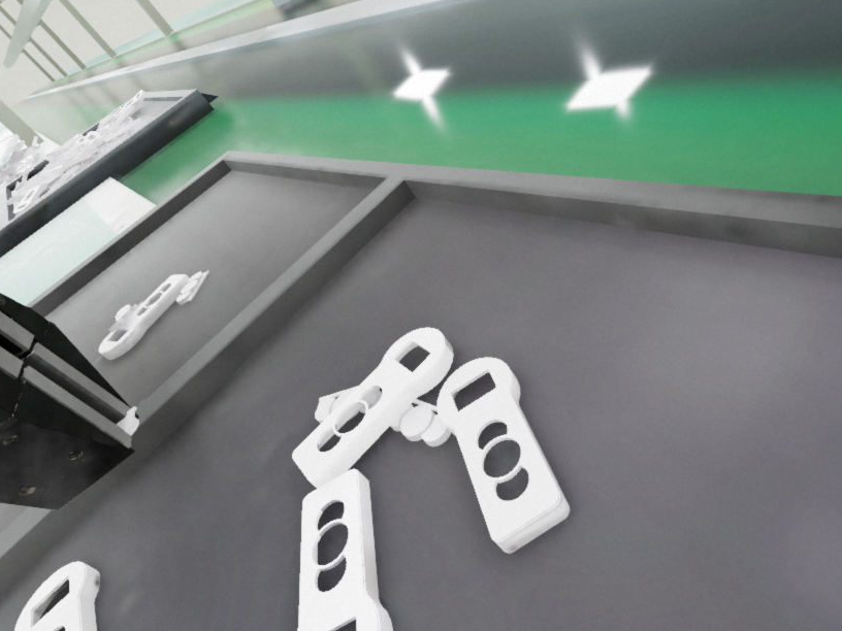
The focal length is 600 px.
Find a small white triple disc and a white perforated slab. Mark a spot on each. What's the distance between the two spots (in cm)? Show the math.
Small white triple disc: pixel (427, 426), depth ≈ 17.5 cm
White perforated slab: pixel (393, 397), depth ≈ 18.1 cm
Offset across the image ≈ 1.3 cm
Depth offset = 18.1 − 17.5 = 0.6 cm
Distance = √(offset across the image² + depth offset²) = √(1.3² + 0.6²) = 1.4 cm
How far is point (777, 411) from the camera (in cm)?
13.4
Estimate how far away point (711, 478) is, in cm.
12.9
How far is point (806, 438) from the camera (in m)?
0.126
